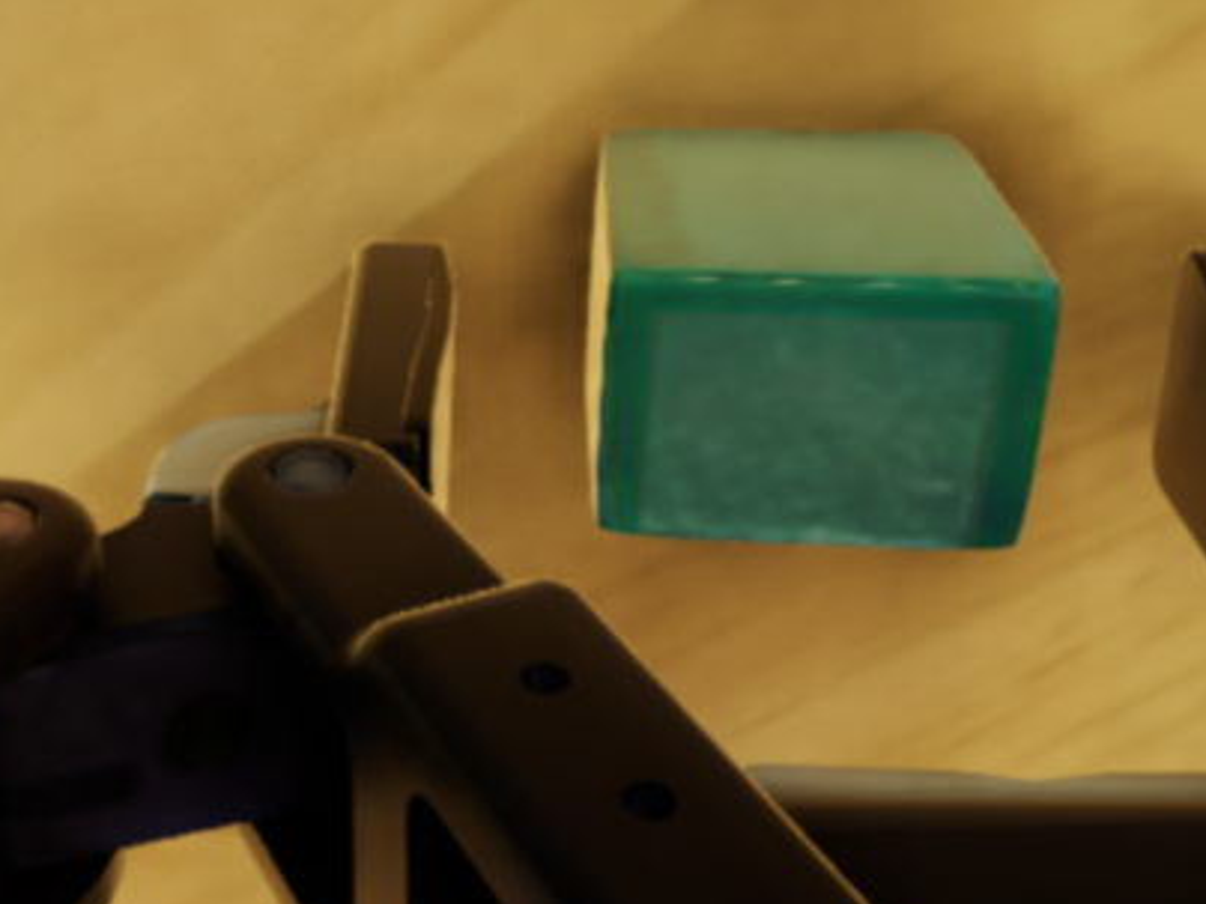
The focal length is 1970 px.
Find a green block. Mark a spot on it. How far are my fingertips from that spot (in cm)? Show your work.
Where the fingertips would meet: pixel (795, 321), depth ≈ 17.0 cm
Green block: pixel (726, 359), depth ≈ 14.8 cm
Ahead = object depth − fingertip depth = 14.8 − 17.0 = -2.2 cm
Right of the fingertips ≈ -0.9 cm
Down from the fingertips ≈ 0.2 cm
Distance = √(ahead² + right² + down²) = √((-2.2)² + (-0.9)² + 0.2²) = 2.4 cm
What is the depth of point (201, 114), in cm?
17.6
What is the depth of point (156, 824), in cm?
11.9
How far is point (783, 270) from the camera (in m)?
0.146
